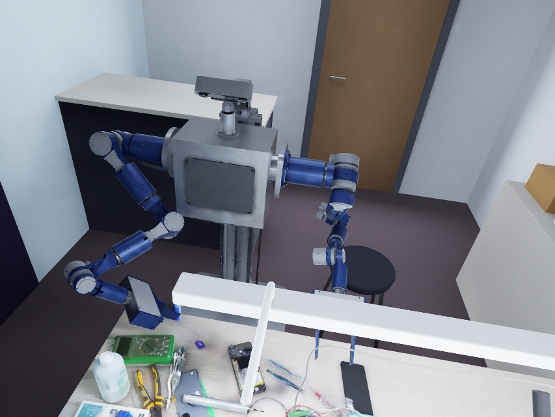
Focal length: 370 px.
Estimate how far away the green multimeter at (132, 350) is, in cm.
101.8
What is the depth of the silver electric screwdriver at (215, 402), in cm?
96.3
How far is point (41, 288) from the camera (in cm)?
217.9
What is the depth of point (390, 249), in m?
2.785
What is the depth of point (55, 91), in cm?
211.0
